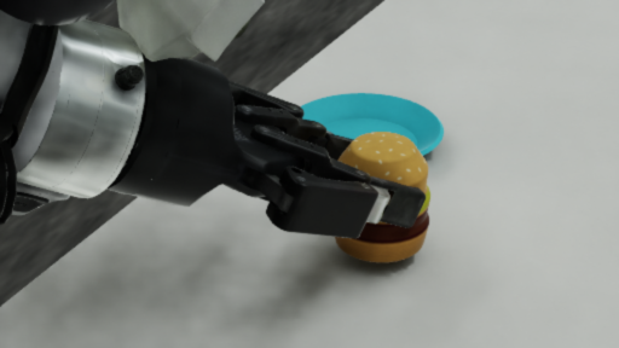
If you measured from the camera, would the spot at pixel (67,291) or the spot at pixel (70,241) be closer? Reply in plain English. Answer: Closer: the spot at pixel (67,291)
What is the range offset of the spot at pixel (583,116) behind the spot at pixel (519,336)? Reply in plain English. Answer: 22 centimeters more distance.
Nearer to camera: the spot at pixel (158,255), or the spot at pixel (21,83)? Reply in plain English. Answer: It looks like the spot at pixel (21,83) is nearer.
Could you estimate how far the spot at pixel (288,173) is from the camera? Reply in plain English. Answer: About 114 centimeters from the camera.
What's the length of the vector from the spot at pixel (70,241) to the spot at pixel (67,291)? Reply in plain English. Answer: Roughly 167 centimeters in a straight line.
